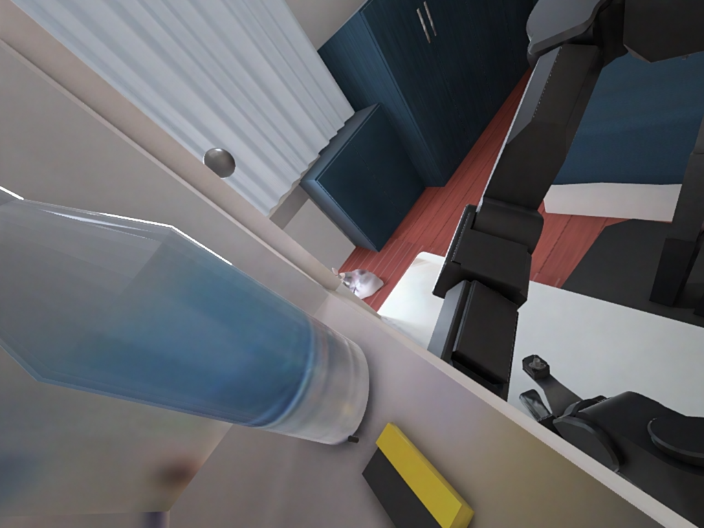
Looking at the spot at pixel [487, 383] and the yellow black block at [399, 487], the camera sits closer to the yellow black block at [399, 487].
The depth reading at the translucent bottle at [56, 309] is 2.6 inches.
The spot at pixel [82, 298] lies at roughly 2.7 inches from the camera.
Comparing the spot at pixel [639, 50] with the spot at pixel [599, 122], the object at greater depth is the spot at pixel [599, 122].
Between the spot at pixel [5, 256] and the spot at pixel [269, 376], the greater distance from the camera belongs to the spot at pixel [269, 376].
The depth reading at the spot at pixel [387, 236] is 89.4 inches.
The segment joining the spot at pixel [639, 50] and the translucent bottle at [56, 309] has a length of 24.8 inches.
